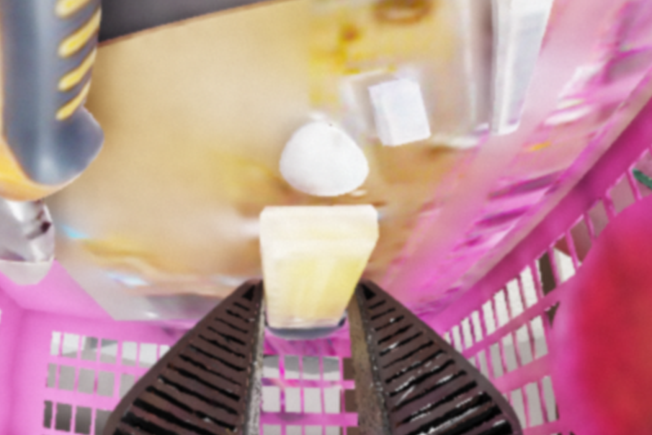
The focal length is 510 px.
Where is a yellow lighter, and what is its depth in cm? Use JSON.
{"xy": [298, 270], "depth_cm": 9.2}
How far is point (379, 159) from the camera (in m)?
0.109
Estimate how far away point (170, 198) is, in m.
0.127
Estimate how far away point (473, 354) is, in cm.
24.3
